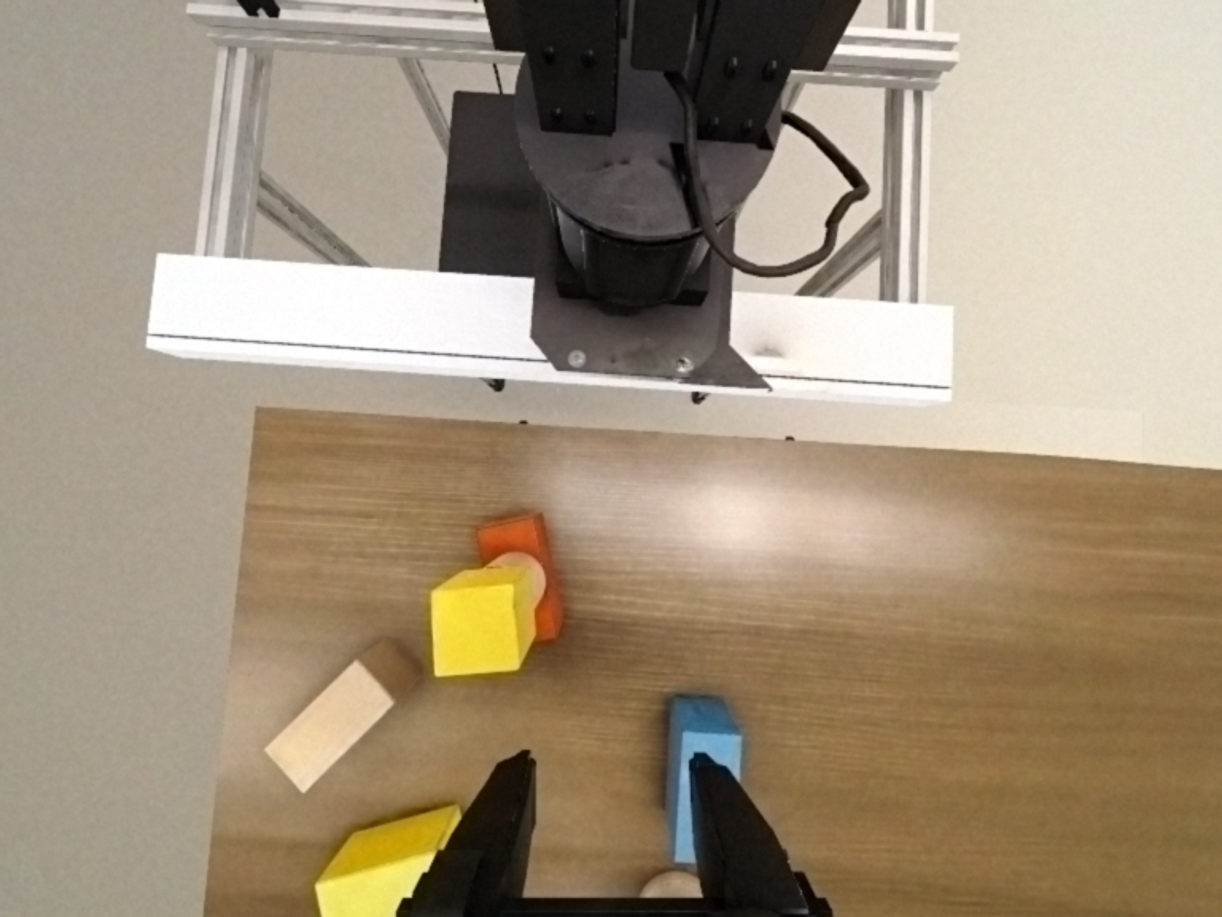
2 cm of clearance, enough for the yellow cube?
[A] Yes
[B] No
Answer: [B]
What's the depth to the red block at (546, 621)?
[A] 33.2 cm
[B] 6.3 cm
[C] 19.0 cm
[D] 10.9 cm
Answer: [C]
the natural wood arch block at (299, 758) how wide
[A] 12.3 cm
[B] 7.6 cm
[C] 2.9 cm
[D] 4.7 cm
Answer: [C]
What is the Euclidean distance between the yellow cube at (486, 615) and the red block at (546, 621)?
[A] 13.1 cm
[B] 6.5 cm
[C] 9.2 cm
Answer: [B]
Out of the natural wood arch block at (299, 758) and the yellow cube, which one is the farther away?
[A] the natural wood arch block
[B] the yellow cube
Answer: [A]
